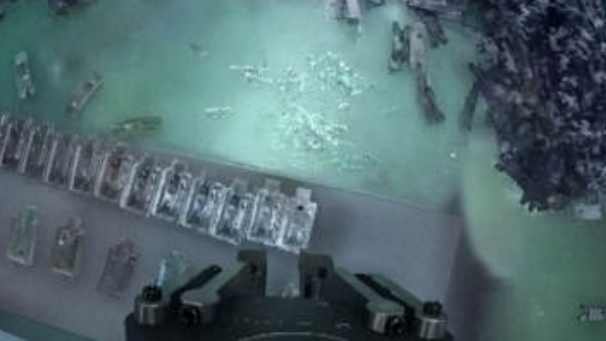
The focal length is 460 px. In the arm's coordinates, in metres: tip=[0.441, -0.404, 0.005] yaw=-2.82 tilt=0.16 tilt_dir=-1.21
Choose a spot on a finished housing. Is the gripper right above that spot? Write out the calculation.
Finished housing: at (136, 183)
Going straight down, the gripper lands at: (279, 245)
Gap right in the picture ≈ -0.089 m
Gap up in the picture ≈ 0.032 m
Picture right, in the arm's axes = (cos(yaw), sin(yaw)) = (cos(-2.82), sin(-2.82)) = (-0.949, -0.316)
Picture up, in the arm's axes = (-sin(yaw), cos(yaw)) = (0.316, -0.949)
Move = gap right × picture right + gap up × picture up = -0.089 × (-0.949, -0.316) + 0.032 × (0.316, -0.949) = (0.095, -0.002) m
Goal = tip + move = (0.441, -0.404) + (0.095, -0.002) = (0.536, -0.406) m
Length of the move = √(0.095² + (-0.002)²) = 0.095 m
Lined up (within 0.02 m)? 0.095 ≥ 0.02, so no
